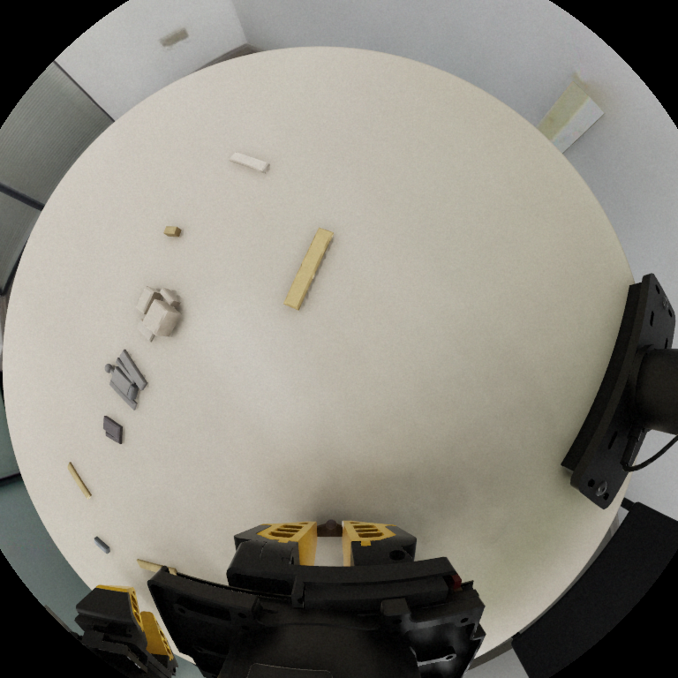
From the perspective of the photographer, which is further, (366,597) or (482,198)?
(482,198)

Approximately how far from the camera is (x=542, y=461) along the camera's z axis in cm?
14.9

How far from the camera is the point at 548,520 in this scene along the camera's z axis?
0.476 ft

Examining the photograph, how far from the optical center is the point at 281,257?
0.534ft

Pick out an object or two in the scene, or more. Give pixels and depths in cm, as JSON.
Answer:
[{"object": "long flat tan block", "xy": [315, 253], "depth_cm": 15.7}, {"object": "large beige block", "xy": [169, 316], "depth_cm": 15.1}]

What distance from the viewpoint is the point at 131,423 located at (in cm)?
16.2

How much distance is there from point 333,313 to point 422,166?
0.125 meters

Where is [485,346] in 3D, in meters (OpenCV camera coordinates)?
(0.092, 0.005, 0.155)

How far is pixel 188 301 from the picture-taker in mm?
164

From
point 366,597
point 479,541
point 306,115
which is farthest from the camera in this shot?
point 306,115

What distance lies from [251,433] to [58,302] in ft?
0.810

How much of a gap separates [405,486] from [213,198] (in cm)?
23.7

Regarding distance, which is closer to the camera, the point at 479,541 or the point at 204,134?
the point at 479,541

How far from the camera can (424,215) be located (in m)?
0.161

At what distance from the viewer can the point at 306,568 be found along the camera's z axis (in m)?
0.063

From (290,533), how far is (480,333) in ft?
0.500

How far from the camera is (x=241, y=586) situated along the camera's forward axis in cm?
6.0

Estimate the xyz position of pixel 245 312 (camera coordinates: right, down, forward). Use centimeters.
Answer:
(-5.7, -1.6, 16.2)
